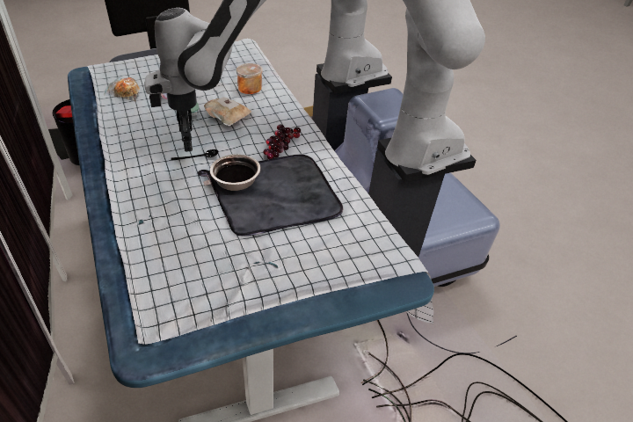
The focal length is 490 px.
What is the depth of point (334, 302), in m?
1.037
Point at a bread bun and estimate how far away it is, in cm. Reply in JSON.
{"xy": [120, 90], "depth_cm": 163.1}
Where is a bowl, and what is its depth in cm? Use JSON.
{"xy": [245, 171], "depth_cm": 131.9}
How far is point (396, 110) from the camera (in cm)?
149.4
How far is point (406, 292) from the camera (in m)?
1.047
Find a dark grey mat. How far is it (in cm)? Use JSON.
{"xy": [274, 204], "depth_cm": 124.6}
